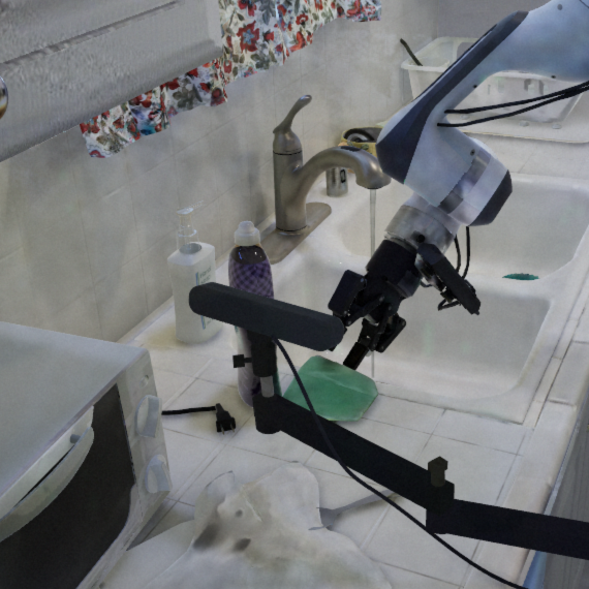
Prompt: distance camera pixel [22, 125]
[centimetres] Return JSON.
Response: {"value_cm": 64.5}

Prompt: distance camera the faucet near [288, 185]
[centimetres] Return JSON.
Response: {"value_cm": 158.1}

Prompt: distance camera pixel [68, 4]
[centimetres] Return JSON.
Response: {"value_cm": 67.2}

